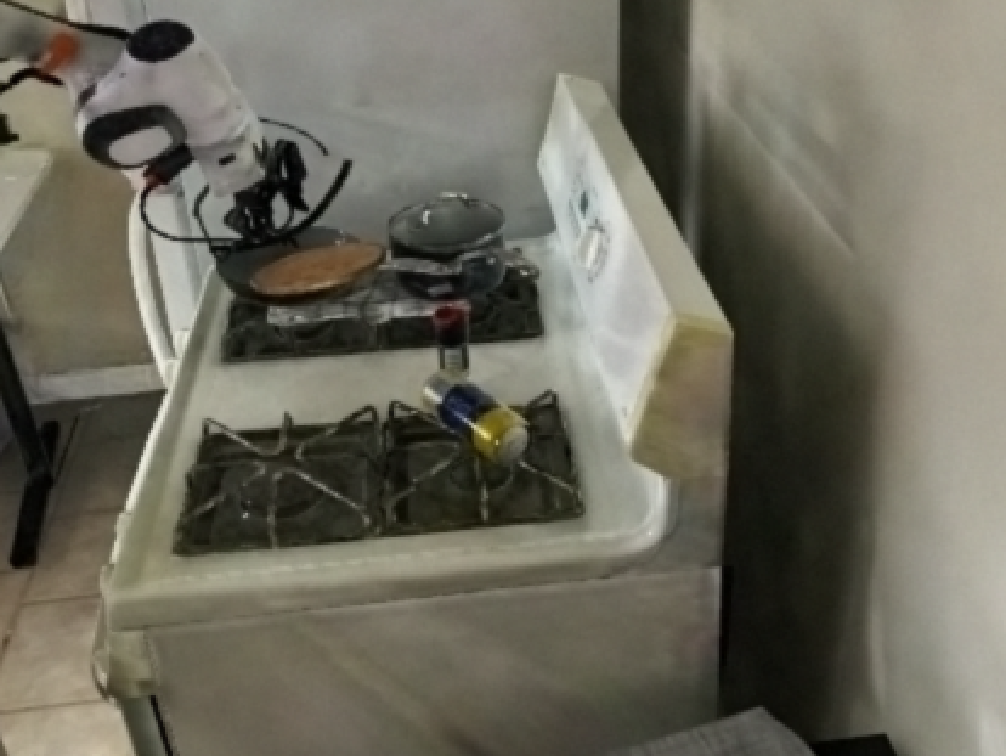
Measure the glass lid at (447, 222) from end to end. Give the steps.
Real size ≈ 16.3 cm
Endpoints: (389, 222), (505, 222)
Size in pixels = 505 - 389 = 116 px
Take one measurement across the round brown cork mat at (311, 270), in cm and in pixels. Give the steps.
Real size ≈ 18.1 cm
Endpoints: (253, 285), (385, 252)
Size in pixels = √((385 - 253)² + (285 - 252)²) = 136 px
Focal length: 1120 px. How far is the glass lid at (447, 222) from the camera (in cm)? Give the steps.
Distance = focal length × real size / size in pixels = 1120 × 16.3 / 116 = 157.4 cm
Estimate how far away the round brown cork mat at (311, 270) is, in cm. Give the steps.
Distance = focal length × real size / size in pixels = 1120 × 18.1 / 136 = 149.1 cm
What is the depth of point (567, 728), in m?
1.258
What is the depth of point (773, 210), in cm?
138.7
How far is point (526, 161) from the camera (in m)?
1.749
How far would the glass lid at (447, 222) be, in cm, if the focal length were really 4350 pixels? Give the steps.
Distance = focal length × real size / size in pixels = 4350 × 16.3 / 116 = 611.2 cm
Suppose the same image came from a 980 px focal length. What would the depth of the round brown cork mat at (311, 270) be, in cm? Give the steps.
Distance = focal length × real size / size in pixels = 980 × 18.1 / 136 = 130.4 cm
